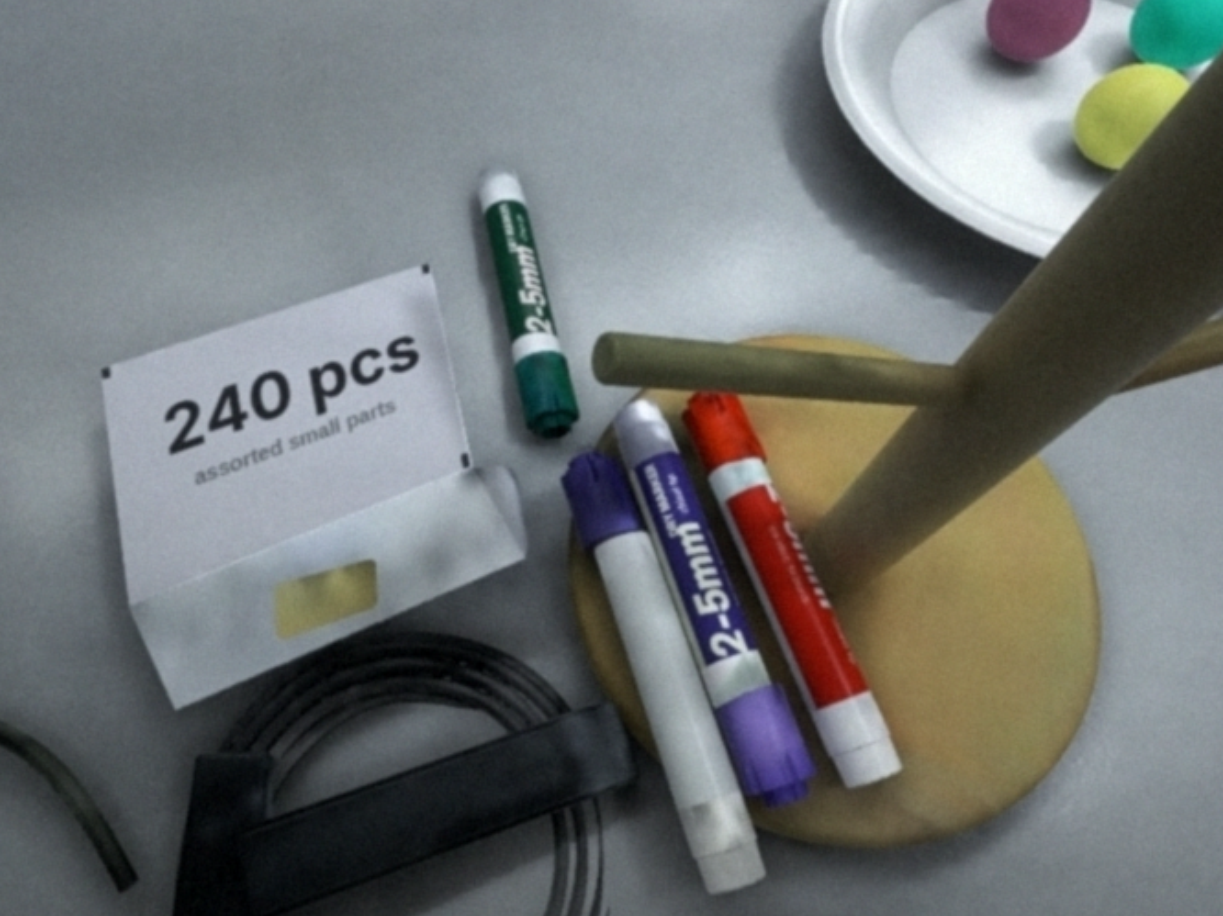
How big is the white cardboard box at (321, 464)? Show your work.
Real size ≈ 10.9 cm
Endpoints: (121, 546), (460, 408)
Apparent size = √((460 − 121)² + (546 − 408)²) = 366 px
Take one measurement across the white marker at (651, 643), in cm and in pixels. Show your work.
Real size ≈ 12.4 cm
Endpoints: (583, 455), (740, 888)
Apparent size = √((740 − 583)² + (888 − 455)²) = 461 px
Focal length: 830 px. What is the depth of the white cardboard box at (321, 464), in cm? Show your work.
Depth = focal length × real size / apparent size = 830 × 10.9 / 366 = 24.7 cm
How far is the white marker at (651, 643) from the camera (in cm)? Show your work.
Depth = focal length × real size / apparent size = 830 × 12.4 / 461 = 22.3 cm
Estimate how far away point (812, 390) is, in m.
0.142
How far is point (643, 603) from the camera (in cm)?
24.2
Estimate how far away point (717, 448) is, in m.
0.264
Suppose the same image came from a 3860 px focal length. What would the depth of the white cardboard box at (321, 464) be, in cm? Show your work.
Depth = focal length × real size / apparent size = 3860 × 10.9 / 366 = 115.0 cm
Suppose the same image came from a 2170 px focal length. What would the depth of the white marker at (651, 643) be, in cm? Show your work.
Depth = focal length × real size / apparent size = 2170 × 12.4 / 461 = 58.4 cm
